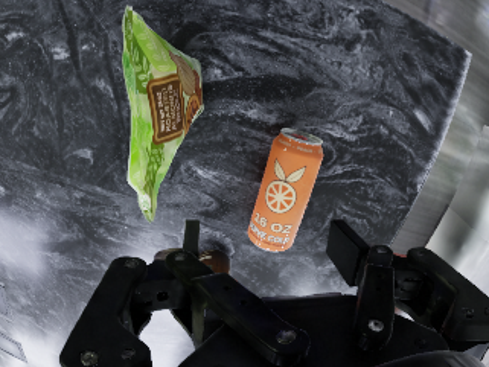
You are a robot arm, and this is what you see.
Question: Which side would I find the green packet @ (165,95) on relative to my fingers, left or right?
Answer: Left

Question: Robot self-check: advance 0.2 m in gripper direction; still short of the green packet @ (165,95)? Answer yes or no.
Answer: No

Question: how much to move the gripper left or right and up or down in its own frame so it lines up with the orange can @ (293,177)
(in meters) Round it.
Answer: 0.07 m to the right; 0.02 m down

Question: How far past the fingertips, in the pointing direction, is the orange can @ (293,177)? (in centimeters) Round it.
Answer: About 18 cm

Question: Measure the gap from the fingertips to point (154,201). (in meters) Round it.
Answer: About 0.12 m

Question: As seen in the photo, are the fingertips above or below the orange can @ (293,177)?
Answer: Below

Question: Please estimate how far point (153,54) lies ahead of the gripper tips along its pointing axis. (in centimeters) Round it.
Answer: About 10 cm

